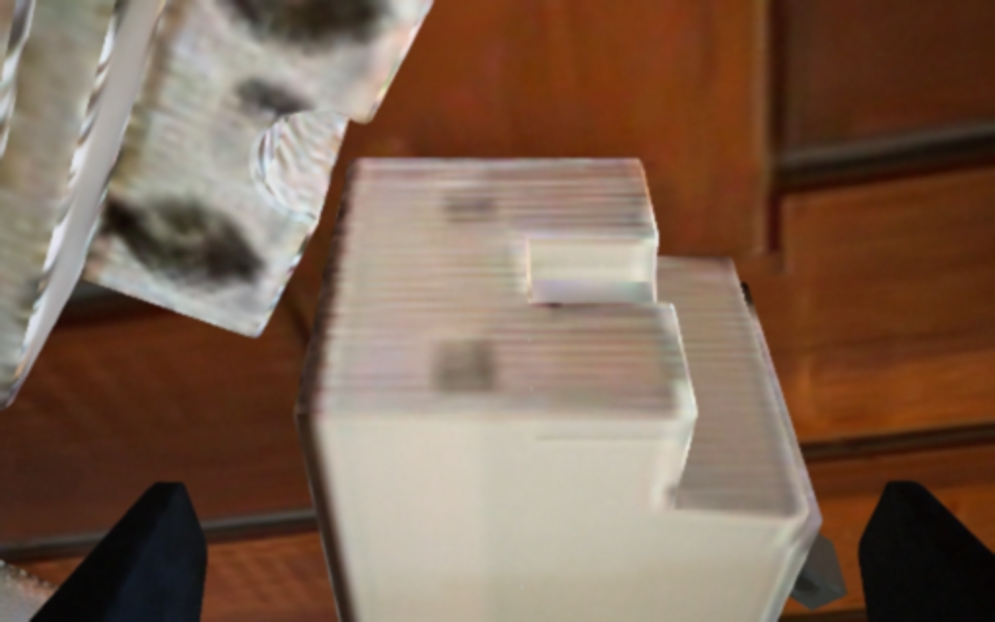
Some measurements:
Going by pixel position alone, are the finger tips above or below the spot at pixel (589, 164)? Below
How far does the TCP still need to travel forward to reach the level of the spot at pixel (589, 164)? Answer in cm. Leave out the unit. 2.1
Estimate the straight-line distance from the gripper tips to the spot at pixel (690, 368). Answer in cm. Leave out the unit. 2.4
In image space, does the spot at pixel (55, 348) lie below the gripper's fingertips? No
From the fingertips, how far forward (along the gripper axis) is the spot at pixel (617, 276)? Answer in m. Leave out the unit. 0.009
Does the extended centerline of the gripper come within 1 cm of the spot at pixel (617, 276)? No
